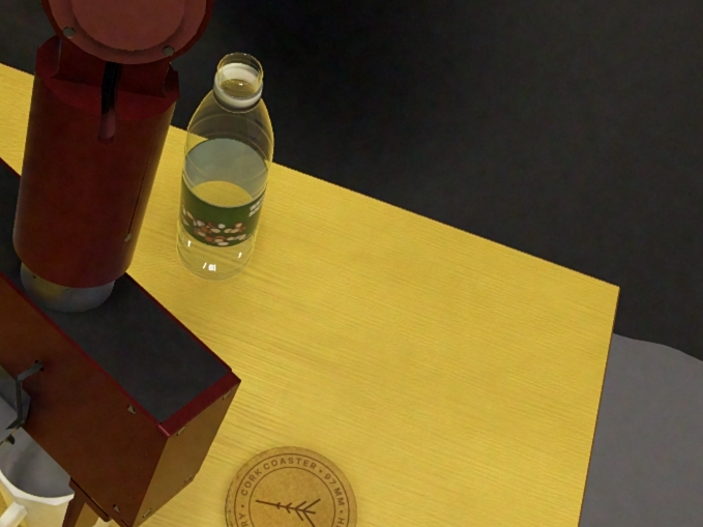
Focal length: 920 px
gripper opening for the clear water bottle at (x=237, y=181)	2.4in
